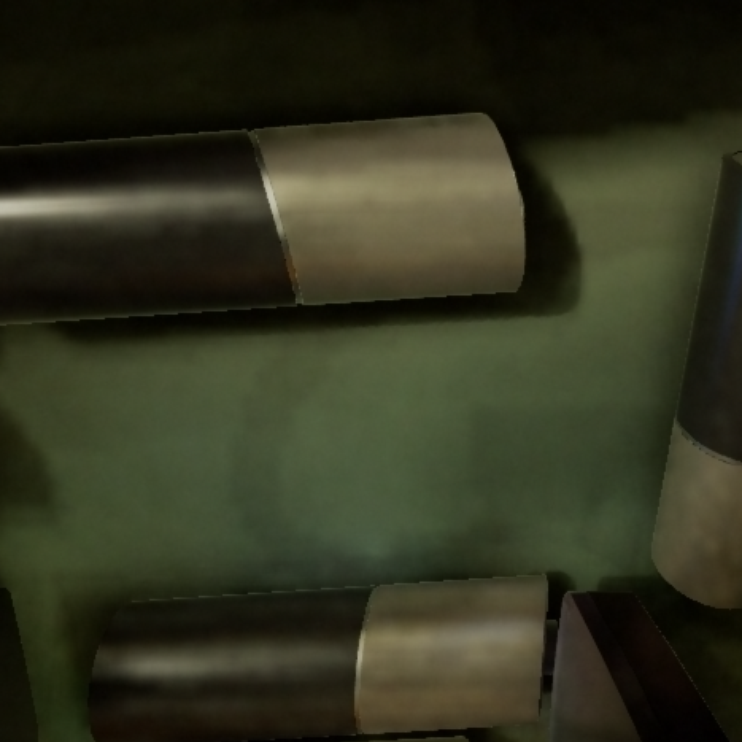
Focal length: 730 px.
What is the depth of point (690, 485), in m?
0.071
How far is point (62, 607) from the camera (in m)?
0.086
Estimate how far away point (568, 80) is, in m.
0.067
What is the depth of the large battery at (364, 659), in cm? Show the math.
Physical span: about 4.7 cm
Edge pixels: (90, 677), (555, 648)
Span in the image = sqrt((555 - 90)^2 + (677 - 648)^2) = 466 px
Distance from the camera = focal length * physical span / span in the image = 730 * 4.7 / 466 = 7.4 cm
